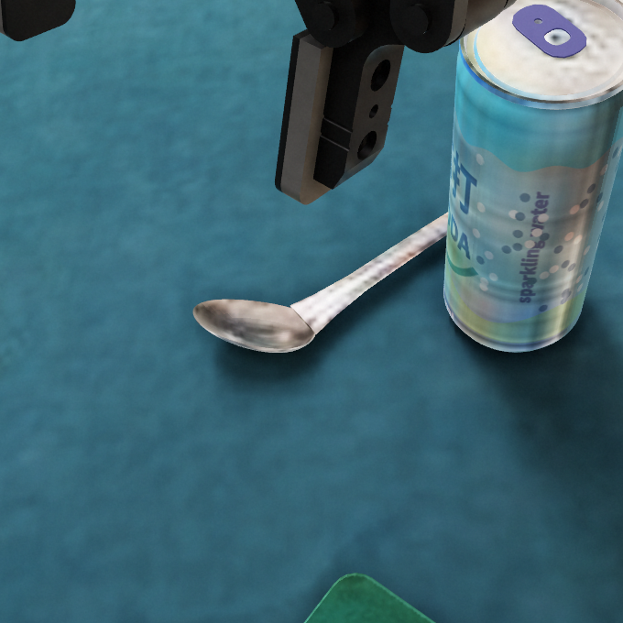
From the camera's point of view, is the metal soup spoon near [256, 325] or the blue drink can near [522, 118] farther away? metal soup spoon
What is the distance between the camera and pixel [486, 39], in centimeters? 31.3
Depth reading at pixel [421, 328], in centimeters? 41.9
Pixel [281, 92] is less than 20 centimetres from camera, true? no
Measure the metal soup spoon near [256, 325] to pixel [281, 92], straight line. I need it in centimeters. 13.7
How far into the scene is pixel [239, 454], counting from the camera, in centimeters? 39.3
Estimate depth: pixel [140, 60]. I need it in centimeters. 51.9
